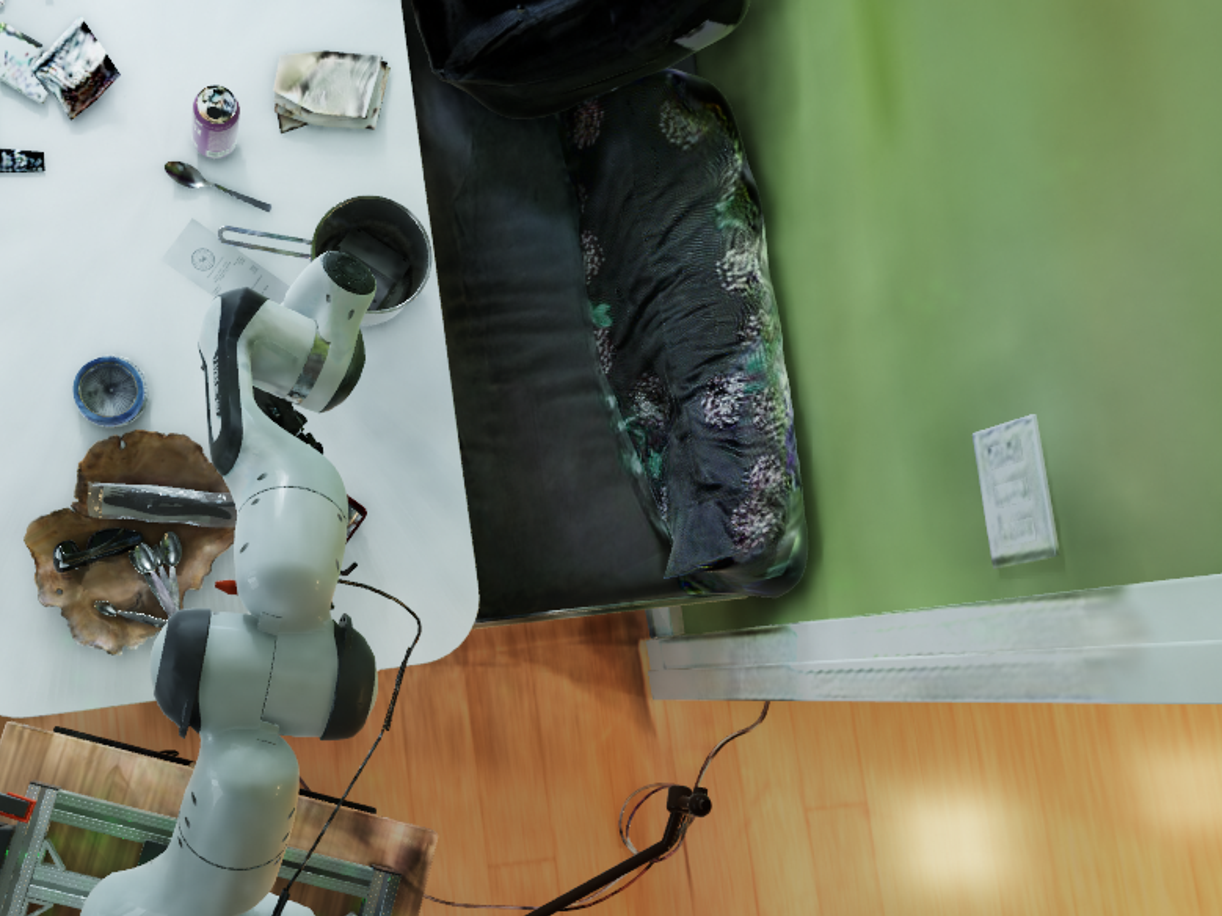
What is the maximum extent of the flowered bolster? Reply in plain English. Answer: around 85 cm
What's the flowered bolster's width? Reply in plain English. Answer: Somewhere near 30 cm.
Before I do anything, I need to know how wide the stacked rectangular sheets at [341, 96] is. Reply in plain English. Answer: My estimate is 15 cm.
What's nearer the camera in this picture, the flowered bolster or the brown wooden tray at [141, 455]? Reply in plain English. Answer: The brown wooden tray is closest.
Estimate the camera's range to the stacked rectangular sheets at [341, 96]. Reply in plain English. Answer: The depth is 195 cm.
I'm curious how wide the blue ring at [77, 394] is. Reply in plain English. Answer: 10 cm
